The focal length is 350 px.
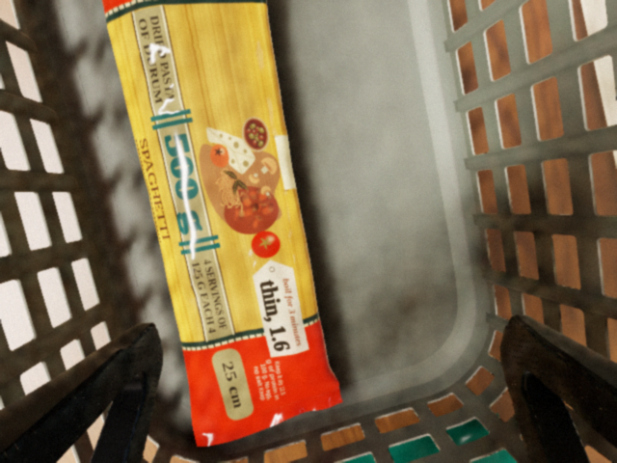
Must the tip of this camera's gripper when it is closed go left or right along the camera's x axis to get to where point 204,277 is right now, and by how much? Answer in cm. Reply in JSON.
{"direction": "left", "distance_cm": 6.2}

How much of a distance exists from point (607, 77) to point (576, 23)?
0.157ft

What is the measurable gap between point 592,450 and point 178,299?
0.367 meters

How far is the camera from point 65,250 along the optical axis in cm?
17.0

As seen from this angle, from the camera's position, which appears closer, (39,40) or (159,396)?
(39,40)

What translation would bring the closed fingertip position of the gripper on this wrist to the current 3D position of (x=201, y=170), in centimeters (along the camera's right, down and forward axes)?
(-6.2, -6.3, 8.9)

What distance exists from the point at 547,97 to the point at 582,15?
0.067m

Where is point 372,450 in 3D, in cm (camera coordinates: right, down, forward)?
(3.6, 12.3, 19.5)

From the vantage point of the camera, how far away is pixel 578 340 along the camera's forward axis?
0.948 ft

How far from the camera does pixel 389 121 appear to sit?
0.736 ft

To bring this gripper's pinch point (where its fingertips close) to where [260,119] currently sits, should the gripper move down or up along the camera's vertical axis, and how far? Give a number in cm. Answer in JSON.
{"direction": "up", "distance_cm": 9.1}

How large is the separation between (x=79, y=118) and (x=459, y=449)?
27.8cm

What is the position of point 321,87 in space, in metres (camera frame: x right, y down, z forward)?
(0.008, -0.090, 0.217)

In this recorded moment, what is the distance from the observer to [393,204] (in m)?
0.229

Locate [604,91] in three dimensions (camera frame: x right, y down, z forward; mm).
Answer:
(229, -108, 268)

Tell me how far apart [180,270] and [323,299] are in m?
0.091

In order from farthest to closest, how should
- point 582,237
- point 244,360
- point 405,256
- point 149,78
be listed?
point 405,256 > point 244,360 > point 149,78 > point 582,237

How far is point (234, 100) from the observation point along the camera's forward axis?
185 mm

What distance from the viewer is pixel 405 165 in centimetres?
22.8

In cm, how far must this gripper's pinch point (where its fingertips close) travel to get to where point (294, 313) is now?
10.5

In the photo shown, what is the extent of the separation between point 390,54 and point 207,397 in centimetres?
23.8

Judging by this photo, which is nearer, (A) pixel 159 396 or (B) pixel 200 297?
(B) pixel 200 297

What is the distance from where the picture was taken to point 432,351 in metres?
0.242

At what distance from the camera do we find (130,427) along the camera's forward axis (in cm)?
8.3

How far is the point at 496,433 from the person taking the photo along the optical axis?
0.188 meters

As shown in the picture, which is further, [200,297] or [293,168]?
[293,168]

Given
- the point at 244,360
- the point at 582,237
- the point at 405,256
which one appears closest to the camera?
the point at 582,237
